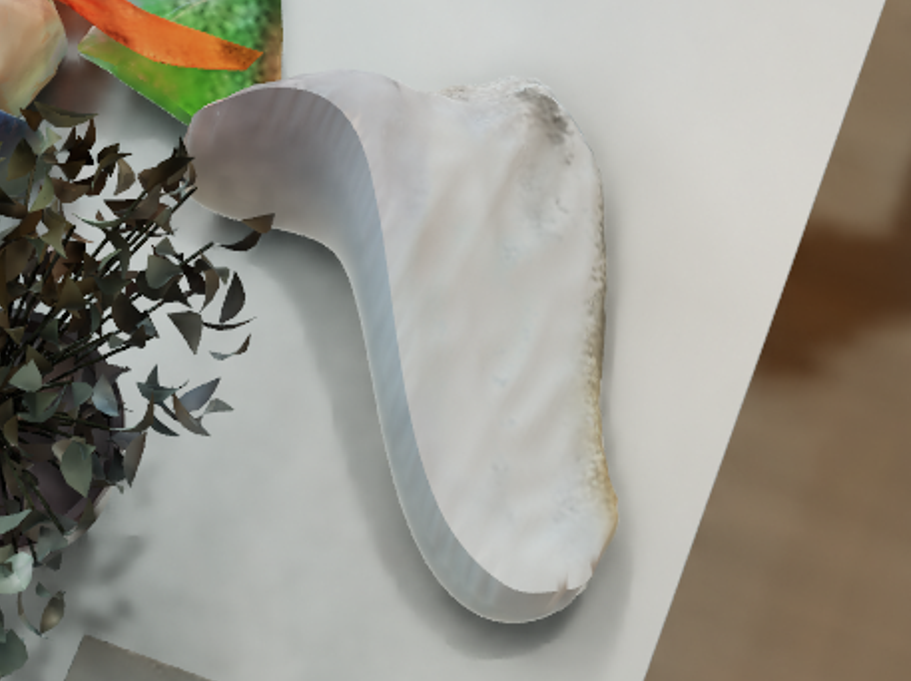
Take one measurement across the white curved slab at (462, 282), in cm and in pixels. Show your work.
Actual size ≈ 28.9 cm
Edge pixels: (326, 71), (617, 523)
Apparent size = √((617 − 326)² + (523 − 71)²) = 538 px
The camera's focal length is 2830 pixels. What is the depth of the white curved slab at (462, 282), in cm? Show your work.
Depth = focal length × actual size / apparent size = 2830 × 28.9 / 538 = 152.0 cm
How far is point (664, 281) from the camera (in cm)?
159.5
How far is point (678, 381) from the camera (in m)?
1.58
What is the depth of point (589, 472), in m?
1.53
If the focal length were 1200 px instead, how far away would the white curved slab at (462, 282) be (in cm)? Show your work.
Depth = focal length × actual size / apparent size = 1200 × 28.9 / 538 = 64.5 cm
